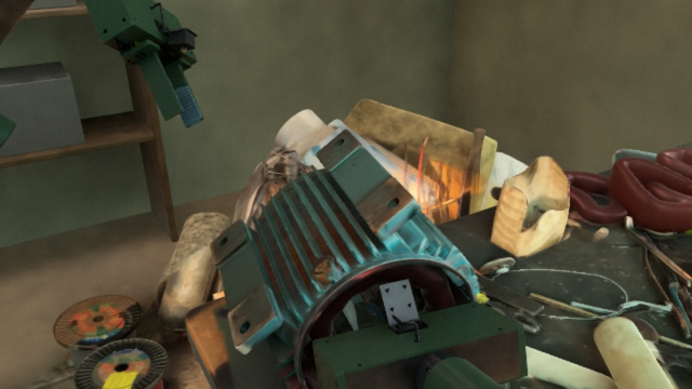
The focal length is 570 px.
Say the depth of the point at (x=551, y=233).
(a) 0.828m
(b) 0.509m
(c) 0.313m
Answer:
(a)
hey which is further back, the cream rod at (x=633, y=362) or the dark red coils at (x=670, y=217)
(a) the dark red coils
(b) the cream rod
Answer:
(a)
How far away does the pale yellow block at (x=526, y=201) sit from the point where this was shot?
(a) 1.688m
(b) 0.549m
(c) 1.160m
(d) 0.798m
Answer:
(d)
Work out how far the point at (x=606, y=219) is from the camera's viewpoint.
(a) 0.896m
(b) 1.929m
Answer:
(a)
